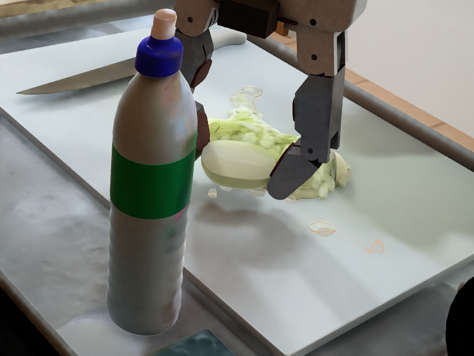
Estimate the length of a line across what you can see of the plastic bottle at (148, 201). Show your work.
True size ≈ 5.4 cm
Edge pixels: (109, 200), (189, 204)
Size in pixels = √((189 - 109)² + (204 - 200)²) = 80 px
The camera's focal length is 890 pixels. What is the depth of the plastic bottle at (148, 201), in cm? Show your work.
Depth = focal length · true size / size in pixels = 890 · 5.4 / 80 = 60.1 cm
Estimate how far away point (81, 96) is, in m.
0.925
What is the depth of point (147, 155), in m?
0.560
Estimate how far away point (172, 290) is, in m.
0.627
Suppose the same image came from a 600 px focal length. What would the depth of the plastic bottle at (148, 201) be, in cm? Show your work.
Depth = focal length · true size / size in pixels = 600 · 5.4 / 80 = 40.5 cm
